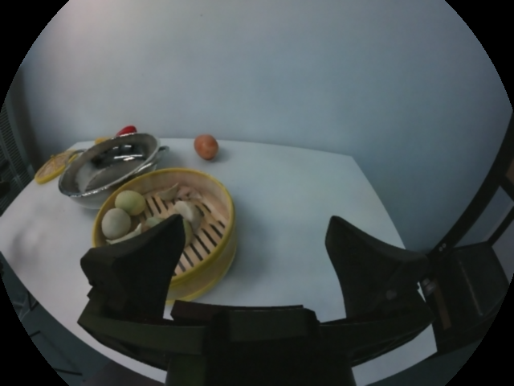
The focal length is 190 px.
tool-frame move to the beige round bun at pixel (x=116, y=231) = left: 7.6 in; down: 2.4 in; forward: 2.6 in
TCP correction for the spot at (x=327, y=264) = right: 4.4 in; down: 5.3 in
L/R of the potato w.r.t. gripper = left
